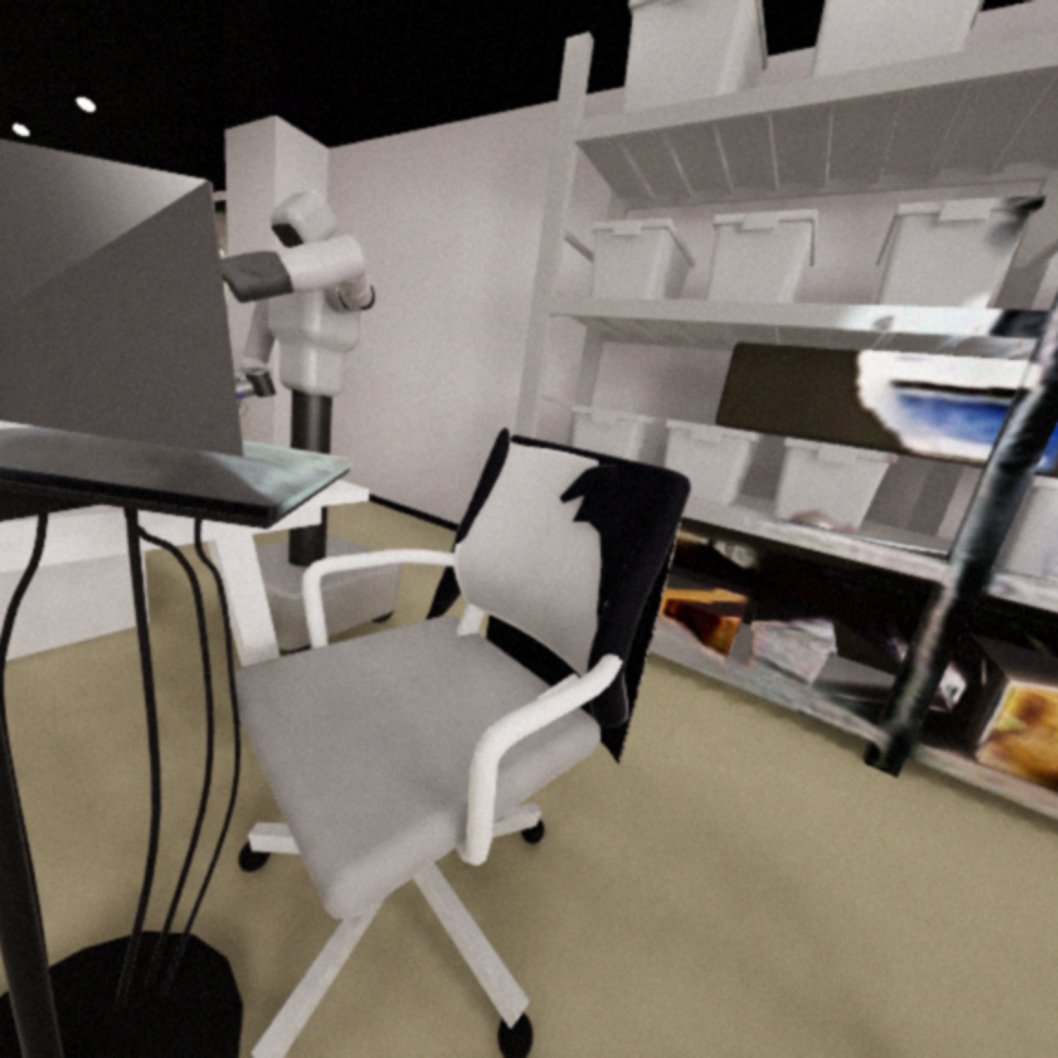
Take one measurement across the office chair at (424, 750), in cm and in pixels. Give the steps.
True size ≈ 49.0 cm
Edge pixels: (253, 750), (592, 750)
Size in pixels = 592 - 253 = 339 px
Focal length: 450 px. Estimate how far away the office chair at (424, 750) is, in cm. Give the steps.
Distance = focal length * true size / size in pixels = 450 * 49.0 / 339 = 65.0 cm
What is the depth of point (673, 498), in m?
0.69
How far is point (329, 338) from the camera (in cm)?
143.7
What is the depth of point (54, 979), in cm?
67.4
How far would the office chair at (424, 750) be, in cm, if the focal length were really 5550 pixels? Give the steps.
Distance = focal length * true size / size in pixels = 5550 * 49.0 / 339 = 802.2 cm
